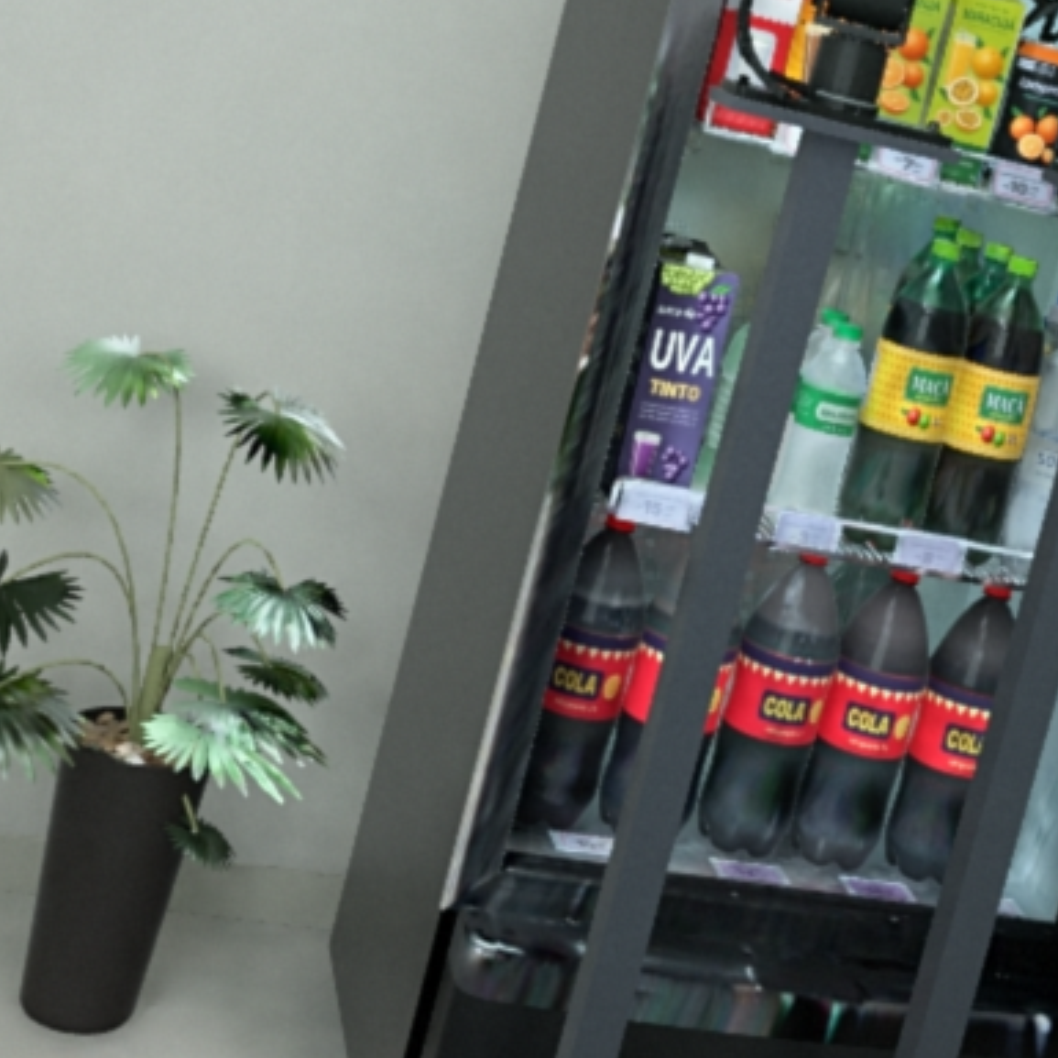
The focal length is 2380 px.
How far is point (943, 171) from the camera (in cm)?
240.6
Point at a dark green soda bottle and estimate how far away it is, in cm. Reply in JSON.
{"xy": [963, 512], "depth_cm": 245.7}
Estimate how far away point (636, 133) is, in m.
2.260
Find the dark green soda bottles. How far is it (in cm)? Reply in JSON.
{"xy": [888, 463], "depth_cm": 242.4}
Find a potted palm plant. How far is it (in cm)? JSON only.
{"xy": [136, 853], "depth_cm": 252.0}
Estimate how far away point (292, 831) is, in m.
2.921
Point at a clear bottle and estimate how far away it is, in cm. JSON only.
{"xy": [801, 468], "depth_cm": 240.2}
